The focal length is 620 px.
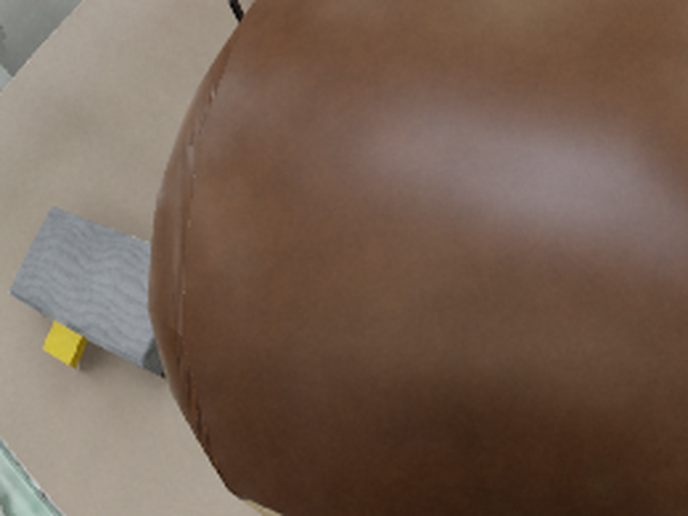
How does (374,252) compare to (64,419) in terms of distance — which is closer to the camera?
(374,252)

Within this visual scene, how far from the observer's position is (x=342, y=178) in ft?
0.256

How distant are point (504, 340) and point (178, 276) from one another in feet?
0.169

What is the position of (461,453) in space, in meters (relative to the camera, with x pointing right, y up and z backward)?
(0.014, -0.025, -0.075)

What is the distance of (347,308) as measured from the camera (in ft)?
0.248

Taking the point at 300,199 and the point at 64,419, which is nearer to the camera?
the point at 300,199

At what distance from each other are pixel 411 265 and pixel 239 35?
55 mm

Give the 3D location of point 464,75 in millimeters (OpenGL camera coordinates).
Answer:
(15, 24, -77)

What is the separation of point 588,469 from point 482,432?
0.048 ft

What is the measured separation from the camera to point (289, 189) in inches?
3.20

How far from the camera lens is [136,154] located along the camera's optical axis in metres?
0.474

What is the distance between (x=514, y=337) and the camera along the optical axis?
68 millimetres

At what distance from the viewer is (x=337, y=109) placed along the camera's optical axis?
0.262ft

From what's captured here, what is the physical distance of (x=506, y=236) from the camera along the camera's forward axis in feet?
0.231

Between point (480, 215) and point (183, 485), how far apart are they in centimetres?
33.1

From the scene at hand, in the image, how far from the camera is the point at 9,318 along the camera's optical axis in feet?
1.468

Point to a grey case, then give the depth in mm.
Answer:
(91, 289), 376 mm

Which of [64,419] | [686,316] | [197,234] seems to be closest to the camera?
[686,316]
